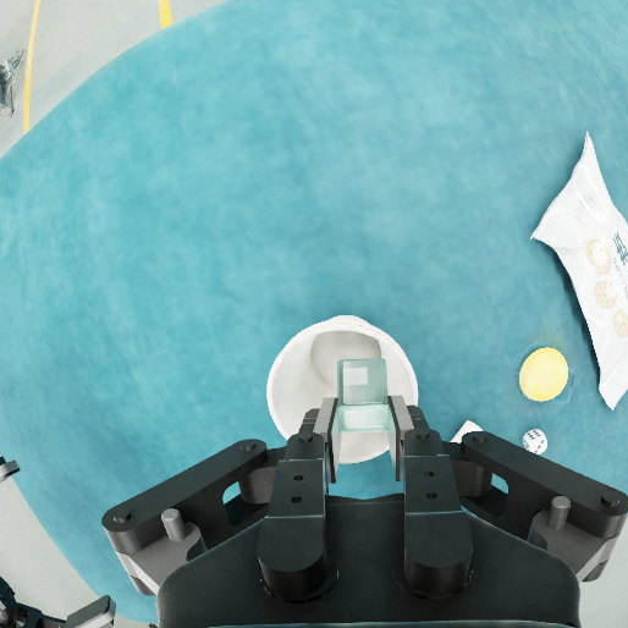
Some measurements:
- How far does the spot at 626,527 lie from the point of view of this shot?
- 98.8 cm.
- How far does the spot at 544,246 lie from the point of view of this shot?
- 23.6 cm.
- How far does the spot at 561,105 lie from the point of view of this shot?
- 21.3 cm.
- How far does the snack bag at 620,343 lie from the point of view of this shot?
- 21.6 cm.
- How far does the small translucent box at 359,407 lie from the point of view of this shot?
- 14.3 cm.
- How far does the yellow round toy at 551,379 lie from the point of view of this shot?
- 23.0 cm.
